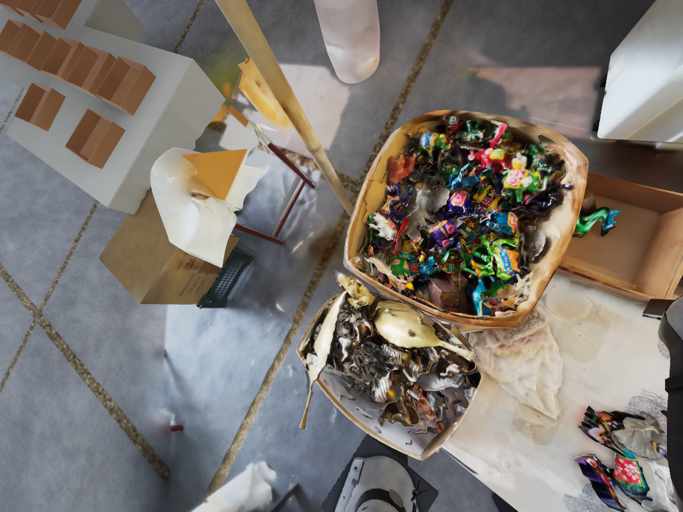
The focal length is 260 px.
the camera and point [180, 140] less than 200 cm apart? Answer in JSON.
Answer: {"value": true}
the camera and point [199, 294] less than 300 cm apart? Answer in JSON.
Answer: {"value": true}
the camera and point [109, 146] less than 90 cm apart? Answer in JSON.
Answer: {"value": false}
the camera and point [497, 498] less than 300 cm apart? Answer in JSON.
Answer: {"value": true}
